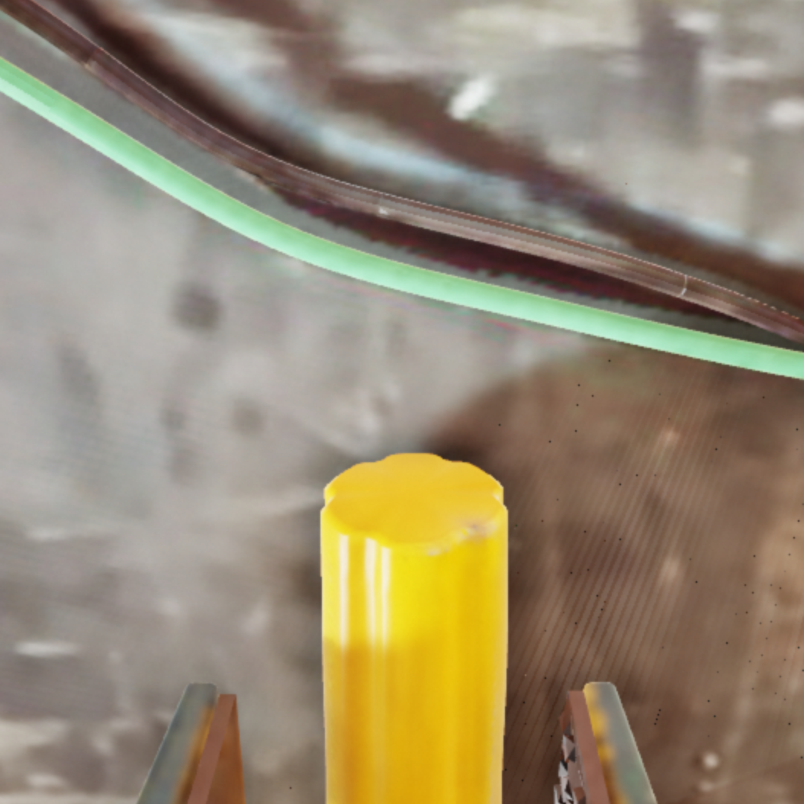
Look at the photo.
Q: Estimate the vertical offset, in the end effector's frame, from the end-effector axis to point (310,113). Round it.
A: Up: 3 inches
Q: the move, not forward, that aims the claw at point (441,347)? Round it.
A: Right: 0 inches / up: 2 inches
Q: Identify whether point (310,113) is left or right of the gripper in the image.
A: Left
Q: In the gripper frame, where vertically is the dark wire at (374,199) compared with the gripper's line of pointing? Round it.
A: Up: 3 inches
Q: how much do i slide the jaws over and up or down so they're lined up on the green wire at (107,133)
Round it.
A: Left: 1 inch / up: 3 inches
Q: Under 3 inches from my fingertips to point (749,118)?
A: No
